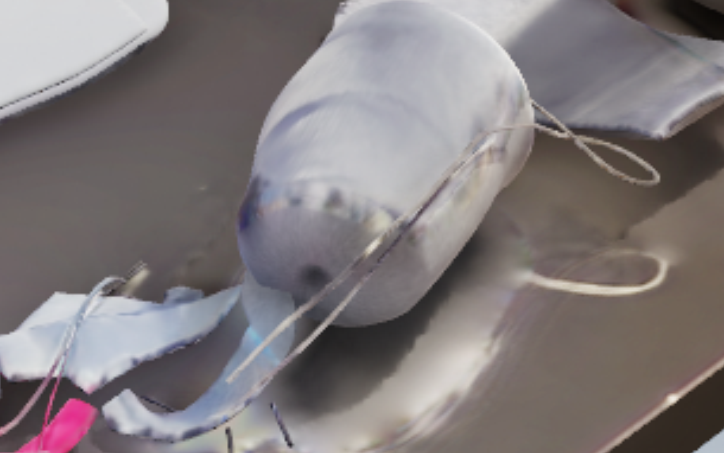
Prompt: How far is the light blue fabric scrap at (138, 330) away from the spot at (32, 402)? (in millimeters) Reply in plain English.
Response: Close to 29mm.

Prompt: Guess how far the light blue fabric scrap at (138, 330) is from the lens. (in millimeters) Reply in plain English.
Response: 636mm from the camera.

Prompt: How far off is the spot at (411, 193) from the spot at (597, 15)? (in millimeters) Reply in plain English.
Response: Just about 103mm.

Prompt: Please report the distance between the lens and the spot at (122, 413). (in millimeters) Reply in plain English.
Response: Roughly 625mm from the viewpoint.

